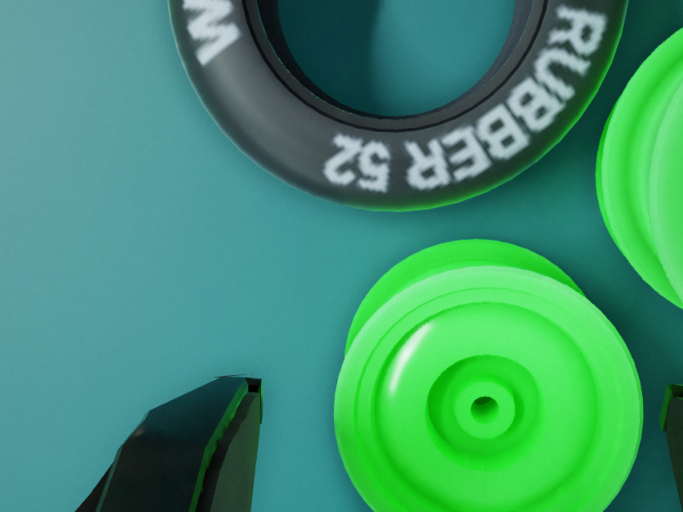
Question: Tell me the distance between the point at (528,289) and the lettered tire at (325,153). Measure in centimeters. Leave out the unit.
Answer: 2.6

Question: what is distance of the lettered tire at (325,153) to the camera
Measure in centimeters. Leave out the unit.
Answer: 10.1

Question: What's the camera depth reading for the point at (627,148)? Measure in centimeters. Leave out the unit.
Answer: 9.9

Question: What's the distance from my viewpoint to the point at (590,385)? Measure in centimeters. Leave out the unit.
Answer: 10.7

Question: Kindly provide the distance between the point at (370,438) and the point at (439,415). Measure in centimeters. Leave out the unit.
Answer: 0.9

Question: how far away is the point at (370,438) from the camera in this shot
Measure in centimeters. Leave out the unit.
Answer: 10.8

